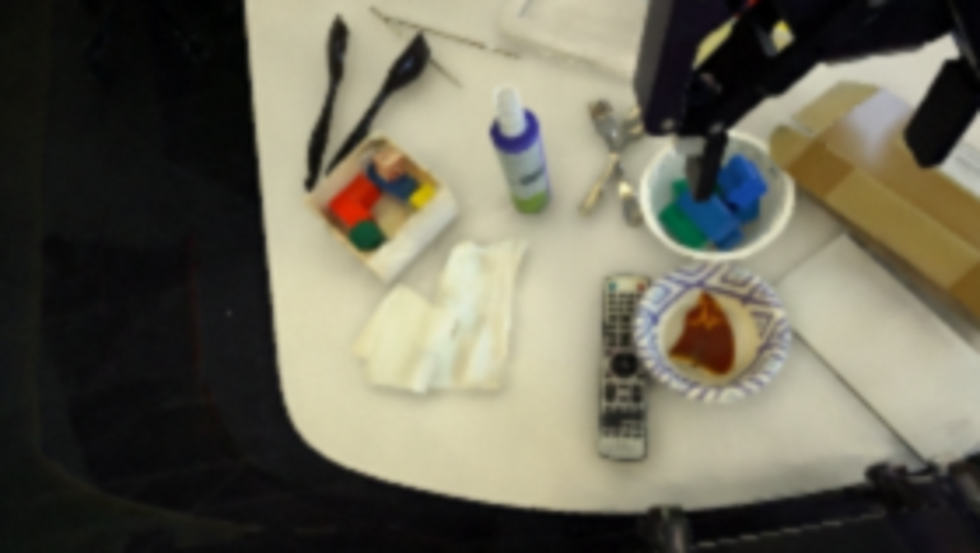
(1) how wide would u say the patterned bowl at (663, 327) is
Use inches. A rough figure will do.
Solution: 6
(2) Length of the straight line joining the white bowl at (656, 187) and the white slab at (880, 337) in inches? A rough figure will do.
Solution: 11
(3) Could you tell me how far apart the patterned bowl at (663, 327) and the spray bottle at (519, 152) really are in inches? A rough figure will do.
Solution: 10
